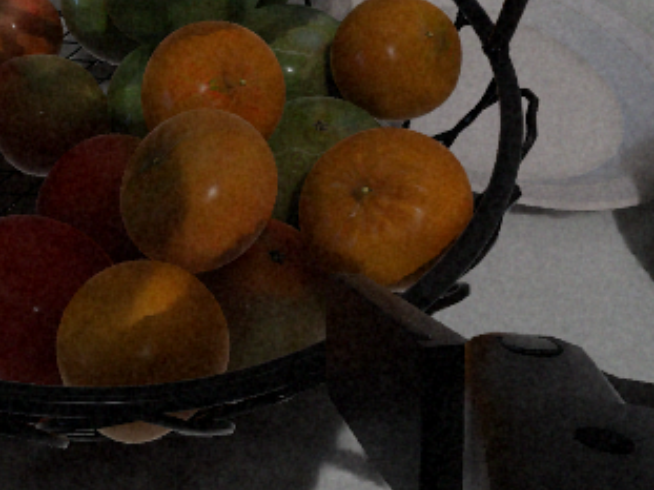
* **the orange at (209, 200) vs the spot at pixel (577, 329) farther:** the spot at pixel (577, 329)
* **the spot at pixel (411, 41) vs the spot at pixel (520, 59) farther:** the spot at pixel (520, 59)
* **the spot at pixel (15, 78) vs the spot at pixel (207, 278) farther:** the spot at pixel (15, 78)
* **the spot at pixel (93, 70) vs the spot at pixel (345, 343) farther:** the spot at pixel (93, 70)
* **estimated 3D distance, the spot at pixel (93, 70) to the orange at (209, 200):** 0.223 m
